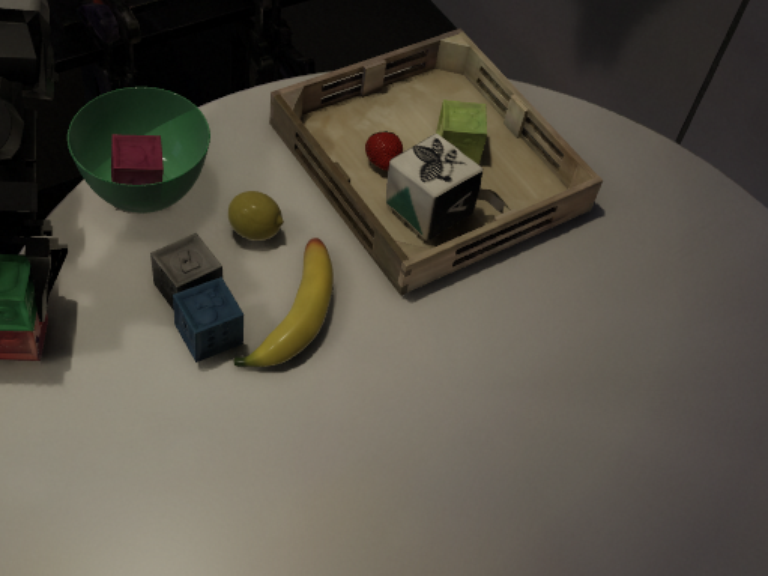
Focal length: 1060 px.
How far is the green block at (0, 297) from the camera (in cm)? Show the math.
Real size ~ 7.4 cm
Edges: (0, 254), (0, 330)
Size in the image = 330 - 254 = 76 px
Depth = focal length * real size / size in the image = 1060 * 7.4 / 76 = 103.2 cm
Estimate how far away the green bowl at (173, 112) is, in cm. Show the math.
Real size ~ 15.3 cm
Edges: (94, 98), (187, 191)
Size in the image = sqrt((187 - 94)**2 + (191 - 98)**2) = 132 px
Depth = focal length * real size / size in the image = 1060 * 15.3 / 132 = 122.9 cm
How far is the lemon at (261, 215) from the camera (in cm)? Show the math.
Real size ~ 5.9 cm
Edges: (228, 215), (282, 215)
Size in the image = 282 - 228 = 54 px
Depth = focal length * real size / size in the image = 1060 * 5.9 / 54 = 115.8 cm
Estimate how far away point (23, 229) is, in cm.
96.6
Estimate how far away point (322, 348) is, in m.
1.122
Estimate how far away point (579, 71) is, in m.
2.264
